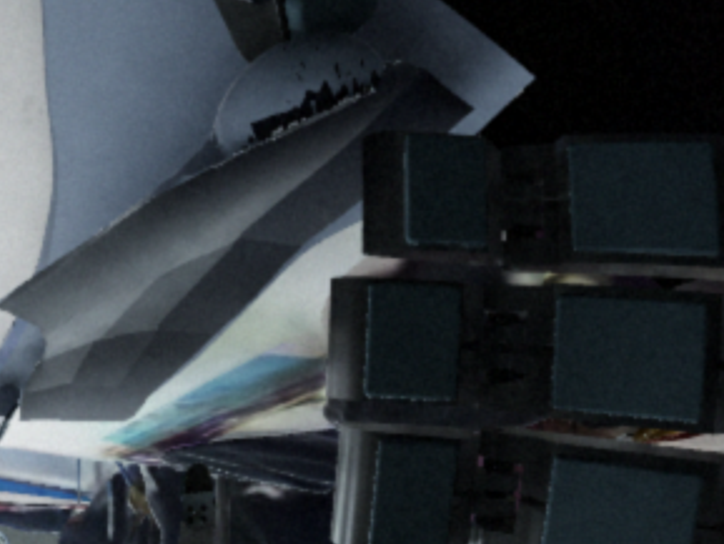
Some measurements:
Estimate the true distance between the dark fabric panel at pixel (311, 134) and the spot at pixel (529, 126). No need to be exact.
Answer: Going straight from the dark fabric panel at pixel (311, 134) to the spot at pixel (529, 126) covers 22 centimetres.
Need to know if the dark fabric panel at pixel (311, 134) is further from the camera than the spot at pixel (234, 332).
Answer: No
Tell me if the spot at pixel (88, 76) is farther away than the spot at pixel (529, 126).
Answer: No
The spot at pixel (88, 76) to the spot at pixel (299, 211), how far? No need to be exact.
Answer: Measured in 3D, the distance from the spot at pixel (88, 76) to the spot at pixel (299, 211) is 7 centimetres.
